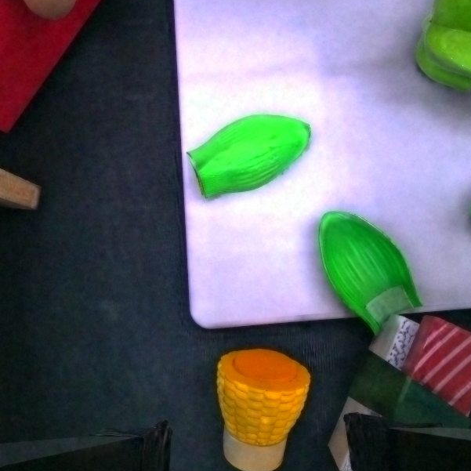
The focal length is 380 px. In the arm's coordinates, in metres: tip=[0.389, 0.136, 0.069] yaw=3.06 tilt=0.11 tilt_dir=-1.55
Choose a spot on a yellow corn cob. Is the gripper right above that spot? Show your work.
Yellow corn cob: at (279, 394)
Spot straight below the gripper: (257, 400)
Offset right in the image ≈ 0.008 m
Offset up in the image ≈ 0.002 m
Image right, in the arm's axes = (cos(yaw), sin(yaw)) = (cos(3.06), sin(3.06)) = (-0.997, 0.082)
Image up, in the arm's axes = (-sin(yaw), cos(yaw)) = (-0.082, -0.997)
Move = offset right · image right + offset up · image up = 0.008 · (-0.997, 0.082) + 0.002 · (-0.082, -0.997) = (-0.008, -0.001) m
New position = tip + move = (0.389, 0.136) + (-0.008, -0.001) = (0.381, 0.135) m
Length of the move = √((-0.008)² + (-0.001)²) = 0.008 m
Lined up (within 0.02 m)? 0.008 < 0.02, so yes
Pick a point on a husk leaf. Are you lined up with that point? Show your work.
Husk leaf: at (228, 167)
Spot straight below the gripper: (257, 400)
Offset right in the image ≈ -0.013 m
Offset up in the image ≈ 0.096 m
Image right, in the arm's axes = (cos(yaw), sin(yaw)) = (cos(3.06), sin(3.06)) = (-0.997, 0.082)
Image up, in the arm's axes = (-sin(yaw), cos(yaw)) = (-0.082, -0.997)
Move = offset right · image right + offset up · image up = -0.013 · (-0.997, 0.082) + 0.096 · (-0.082, -0.997) = (0.005, -0.097) m
New position = tip + move = (0.389, 0.136) + (0.005, -0.097) = (0.394, 0.039) m
Length of the move = √(0.005² + (-0.097)²) = 0.097 m
Lined up (within 0.02 m)? 0.097 ≥ 0.02, so no
